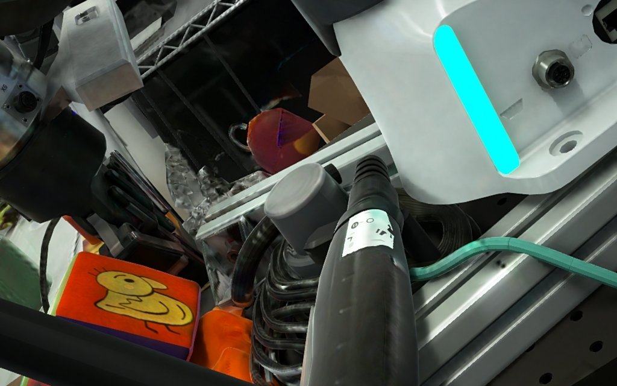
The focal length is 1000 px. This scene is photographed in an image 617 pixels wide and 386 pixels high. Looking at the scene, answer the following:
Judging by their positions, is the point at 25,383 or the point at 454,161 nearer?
the point at 454,161

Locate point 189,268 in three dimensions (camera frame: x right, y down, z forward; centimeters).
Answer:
(-8.6, 5.5, 72.0)

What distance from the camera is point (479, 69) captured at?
0.44 meters

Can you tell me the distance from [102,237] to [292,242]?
0.16 m

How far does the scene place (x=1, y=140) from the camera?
603mm

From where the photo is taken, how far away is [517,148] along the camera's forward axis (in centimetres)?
45.7

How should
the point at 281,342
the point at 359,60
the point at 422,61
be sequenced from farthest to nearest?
the point at 281,342
the point at 359,60
the point at 422,61

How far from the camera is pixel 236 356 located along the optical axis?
55.9cm

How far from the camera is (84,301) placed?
0.55 m

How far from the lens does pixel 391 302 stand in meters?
0.41

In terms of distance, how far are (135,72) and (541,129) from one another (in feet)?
0.83

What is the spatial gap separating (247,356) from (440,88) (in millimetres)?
205

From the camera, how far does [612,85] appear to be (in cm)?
45.4

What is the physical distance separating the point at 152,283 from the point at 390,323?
23.1cm

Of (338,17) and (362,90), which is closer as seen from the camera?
(338,17)

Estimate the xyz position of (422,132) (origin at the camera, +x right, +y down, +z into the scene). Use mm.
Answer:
(54, -29, 475)

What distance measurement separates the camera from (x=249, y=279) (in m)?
0.59
